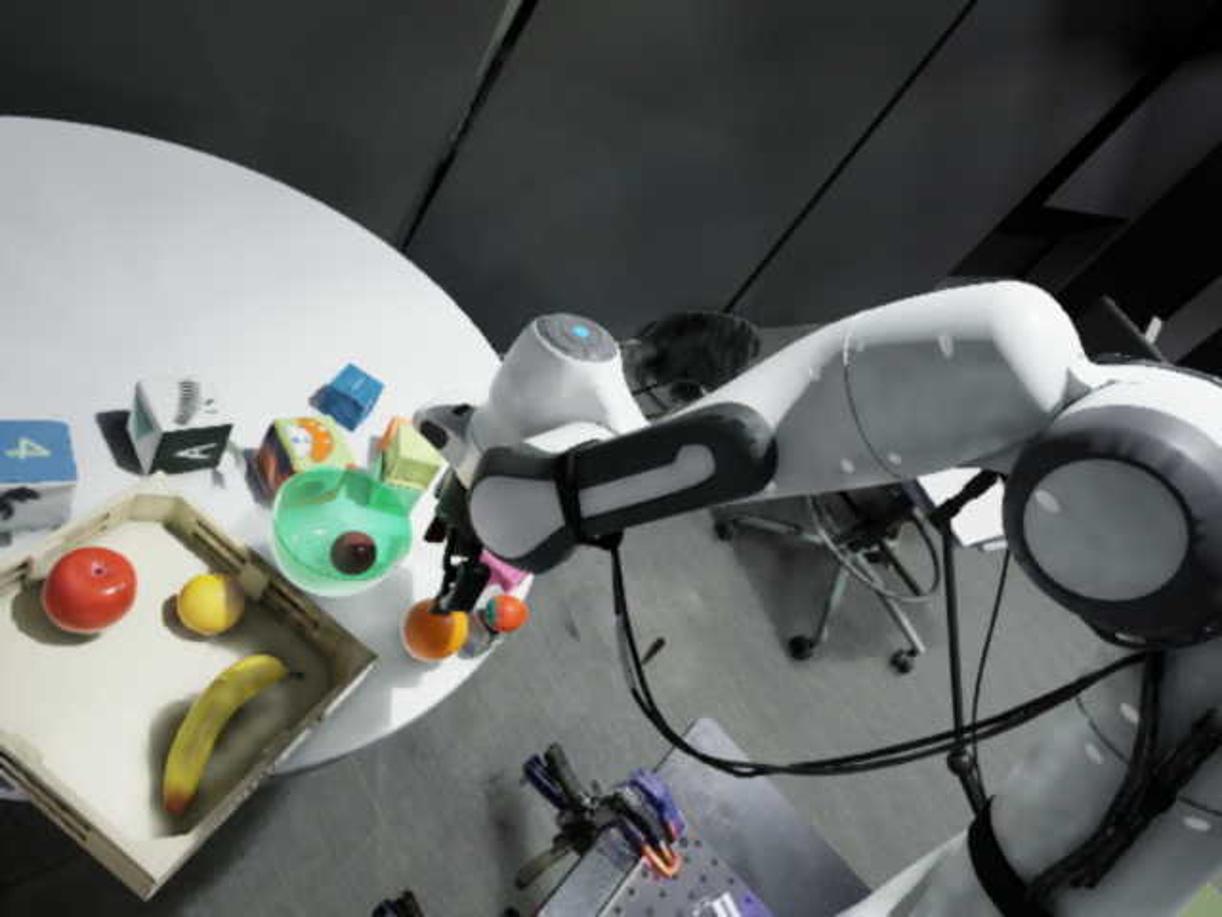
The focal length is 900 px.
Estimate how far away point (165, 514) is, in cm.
94.5
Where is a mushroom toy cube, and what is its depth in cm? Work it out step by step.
Position in the image: (302, 449)
Edge pixels: (255, 469), (339, 432)
Span in the image = sqrt((339 - 255)^2 + (469 - 432)^2) = 92 px
Actual span: about 10.6 cm
Distance from the camera = focal length * actual span / span in the image = 900 * 10.6 / 92 = 103.7 cm
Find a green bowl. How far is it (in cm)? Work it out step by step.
Position in the image: (371, 505)
Edge pixels: (271, 531), (411, 531)
Span in the image = 411 - 271 = 140 px
Actual span: about 15.5 cm
Distance from the camera = focal length * actual span / span in the image = 900 * 15.5 / 140 = 99.6 cm
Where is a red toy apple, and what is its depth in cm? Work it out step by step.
Position in the image: (83, 587)
Edge pixels: (89, 546), (89, 632)
Span in the image = 632 - 546 = 86 px
Actual span: about 7.8 cm
Distance from the camera = focal length * actual span / span in the image = 900 * 7.8 / 86 = 81.6 cm
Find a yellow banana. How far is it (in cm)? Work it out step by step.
Position in the image: (220, 688)
Edge pixels: (164, 782), (276, 659)
Span in the image = sqrt((276 - 164)^2 + (782 - 659)^2) = 166 px
Actual span: about 14.9 cm
Distance from the camera = focal length * actual span / span in the image = 900 * 14.9 / 166 = 80.8 cm
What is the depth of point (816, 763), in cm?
55.2
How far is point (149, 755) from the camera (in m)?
0.805
